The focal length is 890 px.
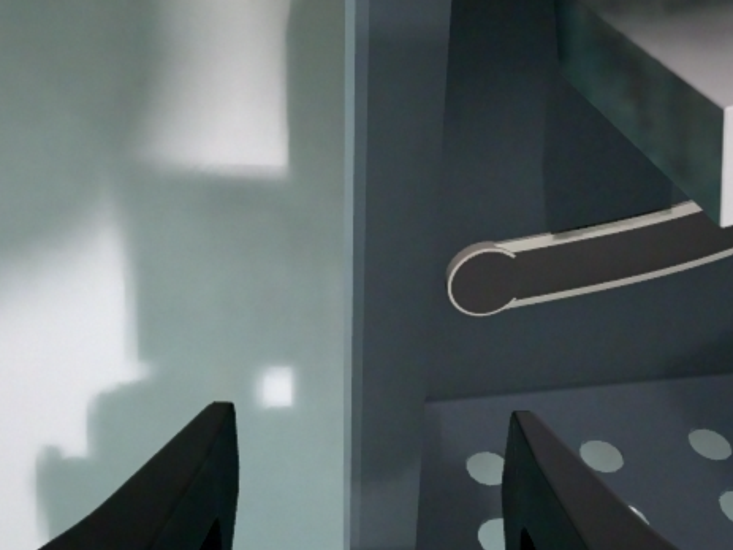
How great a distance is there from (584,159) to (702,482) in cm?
8.6

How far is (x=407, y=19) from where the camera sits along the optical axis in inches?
2.95

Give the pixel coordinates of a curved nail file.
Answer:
[592,262]

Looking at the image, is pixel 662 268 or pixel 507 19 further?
pixel 662 268

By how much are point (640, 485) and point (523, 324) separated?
49 mm

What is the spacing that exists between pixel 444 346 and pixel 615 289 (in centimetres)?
4.7

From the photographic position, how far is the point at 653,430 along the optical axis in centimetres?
23.2

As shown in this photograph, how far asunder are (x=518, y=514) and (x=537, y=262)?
11.7 centimetres

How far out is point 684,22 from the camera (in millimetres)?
152

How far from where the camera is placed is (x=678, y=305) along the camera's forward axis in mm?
235

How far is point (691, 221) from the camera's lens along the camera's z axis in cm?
21.7

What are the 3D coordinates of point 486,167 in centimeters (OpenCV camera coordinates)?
(2.8, -2.5, 20.4)

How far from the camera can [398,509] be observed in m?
0.105

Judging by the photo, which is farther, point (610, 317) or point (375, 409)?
point (610, 317)

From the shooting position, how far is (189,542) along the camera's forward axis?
0.089 metres

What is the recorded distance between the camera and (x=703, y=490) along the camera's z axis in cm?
21.8

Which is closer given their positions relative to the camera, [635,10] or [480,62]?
[635,10]

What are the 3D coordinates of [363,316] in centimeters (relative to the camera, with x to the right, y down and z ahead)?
(0.0, 0.4, 9.0)
